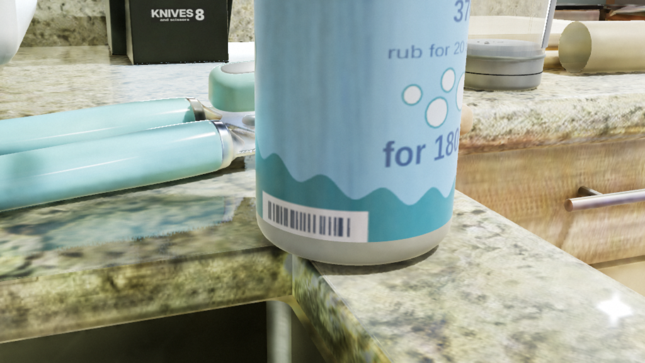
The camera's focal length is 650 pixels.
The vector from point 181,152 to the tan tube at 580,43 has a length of 496 millimetres.
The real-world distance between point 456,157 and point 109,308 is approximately 119 millimetres.
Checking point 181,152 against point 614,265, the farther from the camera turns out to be point 614,265.
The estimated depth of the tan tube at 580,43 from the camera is 637 millimetres.
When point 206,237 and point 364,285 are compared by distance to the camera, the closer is point 364,285.
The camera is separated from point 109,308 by 202 millimetres.
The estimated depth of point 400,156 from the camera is 187 millimetres.
